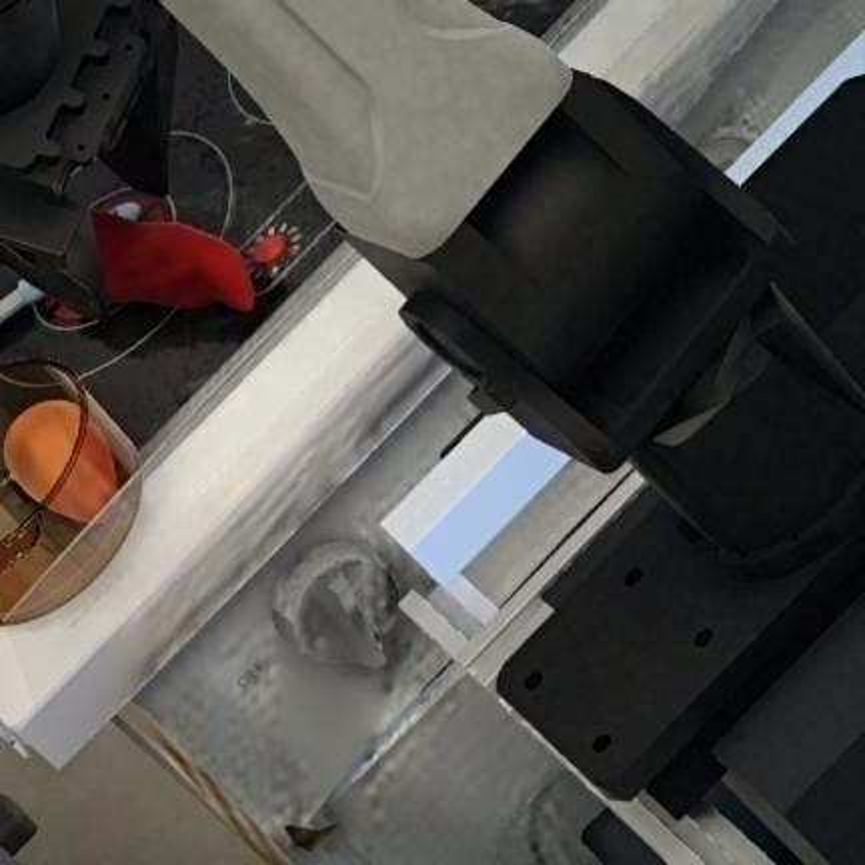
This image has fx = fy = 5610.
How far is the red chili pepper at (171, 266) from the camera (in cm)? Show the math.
Actual span: about 2.8 cm
Edges: (169, 305), (174, 222)
Apparent span = sqrt((174 - 169)^2 + (305 - 222)^2) = 83 px
Depth = focal length * actual span / apparent span = 5610 * 2.8 / 83 = 189.3 cm
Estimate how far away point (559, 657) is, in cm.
156.4
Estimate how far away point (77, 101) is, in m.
1.771
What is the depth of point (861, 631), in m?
1.525
